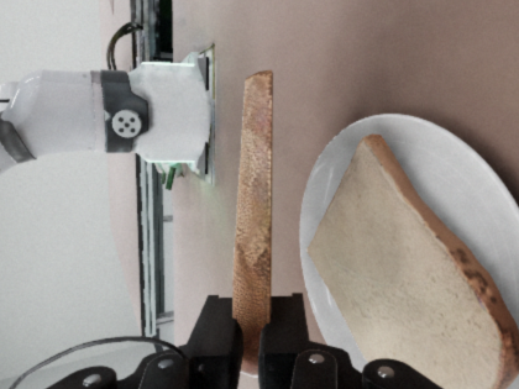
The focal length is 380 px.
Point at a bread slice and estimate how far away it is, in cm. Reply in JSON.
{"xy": [256, 157], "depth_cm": 17.1}
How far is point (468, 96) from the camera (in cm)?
19.2
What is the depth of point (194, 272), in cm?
68.6
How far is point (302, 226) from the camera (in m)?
0.306
